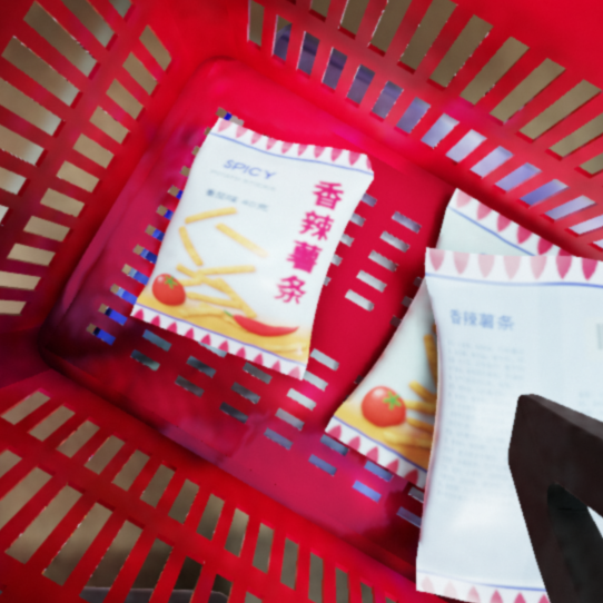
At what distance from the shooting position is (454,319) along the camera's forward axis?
0.817ft

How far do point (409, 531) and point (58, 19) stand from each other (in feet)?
0.887

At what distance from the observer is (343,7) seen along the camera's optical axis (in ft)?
0.679

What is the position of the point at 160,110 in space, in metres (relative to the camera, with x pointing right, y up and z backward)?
(-0.068, 0.093, -0.279)

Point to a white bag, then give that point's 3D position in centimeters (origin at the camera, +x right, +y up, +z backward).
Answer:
(264, 264), at (-1.7, 1.7, -25.9)

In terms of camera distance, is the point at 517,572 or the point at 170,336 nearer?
the point at 517,572

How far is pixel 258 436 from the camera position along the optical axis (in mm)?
295

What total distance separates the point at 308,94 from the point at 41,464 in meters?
0.200

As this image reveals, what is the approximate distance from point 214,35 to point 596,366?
0.222 metres

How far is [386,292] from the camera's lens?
0.966ft

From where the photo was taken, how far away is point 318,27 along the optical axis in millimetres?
226

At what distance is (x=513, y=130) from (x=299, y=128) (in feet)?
0.351

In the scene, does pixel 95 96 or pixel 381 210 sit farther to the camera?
pixel 381 210

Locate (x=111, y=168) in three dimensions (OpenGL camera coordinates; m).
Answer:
(-0.088, 0.062, -0.268)

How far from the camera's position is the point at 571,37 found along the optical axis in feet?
0.549

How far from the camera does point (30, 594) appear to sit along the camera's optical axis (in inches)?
6.82

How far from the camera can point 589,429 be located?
0.079 meters

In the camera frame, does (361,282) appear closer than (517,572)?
No
